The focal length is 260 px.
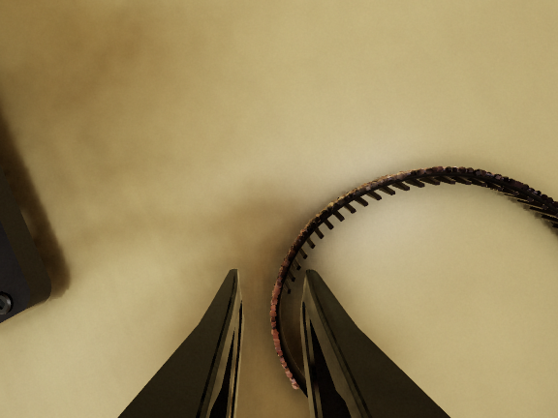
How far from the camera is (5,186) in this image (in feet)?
0.382

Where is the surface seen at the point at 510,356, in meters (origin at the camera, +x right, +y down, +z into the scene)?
(0.096, 0.062, 0.119)

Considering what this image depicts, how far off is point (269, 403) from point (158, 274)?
0.272ft

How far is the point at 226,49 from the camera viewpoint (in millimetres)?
125

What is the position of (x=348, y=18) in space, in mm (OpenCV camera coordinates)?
(30, -86, 121)

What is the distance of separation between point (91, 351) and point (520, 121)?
23.0cm

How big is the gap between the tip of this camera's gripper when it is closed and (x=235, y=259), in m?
0.026

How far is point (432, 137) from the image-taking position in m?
0.120

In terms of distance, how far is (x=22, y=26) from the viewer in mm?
133

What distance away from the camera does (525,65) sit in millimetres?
117

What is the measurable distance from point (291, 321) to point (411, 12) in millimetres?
149

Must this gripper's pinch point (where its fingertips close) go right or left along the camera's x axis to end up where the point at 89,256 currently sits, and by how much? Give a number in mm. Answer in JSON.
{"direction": "left", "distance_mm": 97}

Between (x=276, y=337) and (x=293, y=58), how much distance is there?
12.6 centimetres

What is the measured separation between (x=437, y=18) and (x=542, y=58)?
0.045 m

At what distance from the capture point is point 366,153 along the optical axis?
12.1 cm

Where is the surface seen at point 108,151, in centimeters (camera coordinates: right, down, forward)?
(-9.0, -3.0, 13.0)

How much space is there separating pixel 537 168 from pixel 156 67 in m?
0.177

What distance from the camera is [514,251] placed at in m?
0.118

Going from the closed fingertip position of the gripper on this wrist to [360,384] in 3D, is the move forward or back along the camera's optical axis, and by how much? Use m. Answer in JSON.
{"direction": "back", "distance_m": 0.051}

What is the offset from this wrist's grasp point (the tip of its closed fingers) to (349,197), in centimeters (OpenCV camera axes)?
(3.3, -3.5, 0.3)

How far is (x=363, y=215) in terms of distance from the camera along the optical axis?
0.400ft

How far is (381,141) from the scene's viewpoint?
4.76 inches
